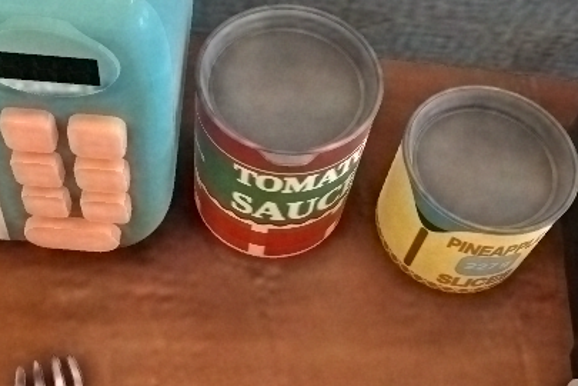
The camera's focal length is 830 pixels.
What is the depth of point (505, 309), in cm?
33.6
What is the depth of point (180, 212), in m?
0.352
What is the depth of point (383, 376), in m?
0.320
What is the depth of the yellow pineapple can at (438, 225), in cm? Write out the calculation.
Real span ≈ 6.0 cm
Edges: (379, 194), (516, 267)
Span in the image = √((516 - 379)² + (267 - 194)²) = 155 px
Depth = focal length · real span / span in the image = 830 · 6.0 / 155 = 32.1 cm
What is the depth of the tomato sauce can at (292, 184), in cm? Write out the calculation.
Real span ≈ 6.0 cm
Edges: (194, 168), (348, 194)
Span in the image = √((348 - 194)² + (194 - 168)²) = 156 px
Depth = focal length · real span / span in the image = 830 · 6.0 / 156 = 31.9 cm
